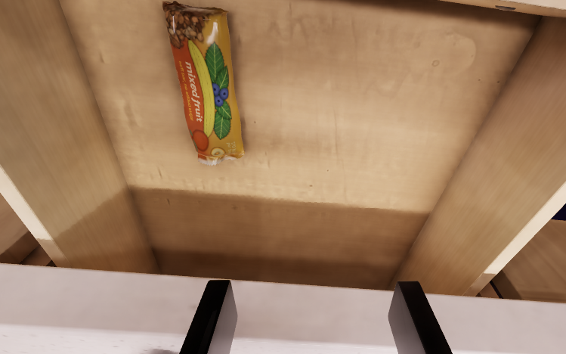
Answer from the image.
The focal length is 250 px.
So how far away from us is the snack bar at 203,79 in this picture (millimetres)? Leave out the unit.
187
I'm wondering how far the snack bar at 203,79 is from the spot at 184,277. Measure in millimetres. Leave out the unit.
138
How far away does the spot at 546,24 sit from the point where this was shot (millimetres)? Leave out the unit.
159
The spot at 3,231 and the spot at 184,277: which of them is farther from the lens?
spot at 3,231
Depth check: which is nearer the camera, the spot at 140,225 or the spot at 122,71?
spot at 122,71
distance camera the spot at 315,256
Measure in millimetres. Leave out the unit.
339
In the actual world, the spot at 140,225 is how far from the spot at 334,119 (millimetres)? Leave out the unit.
261
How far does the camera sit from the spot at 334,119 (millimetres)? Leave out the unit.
223
